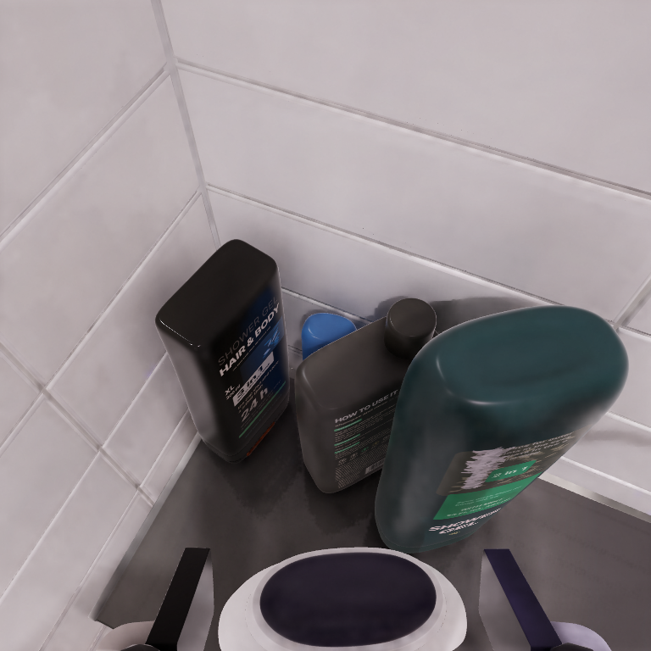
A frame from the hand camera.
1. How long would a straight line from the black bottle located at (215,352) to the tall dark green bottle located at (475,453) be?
0.138 metres.
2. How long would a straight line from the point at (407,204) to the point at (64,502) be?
0.232 metres.
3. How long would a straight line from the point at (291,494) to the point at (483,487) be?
0.182 metres.
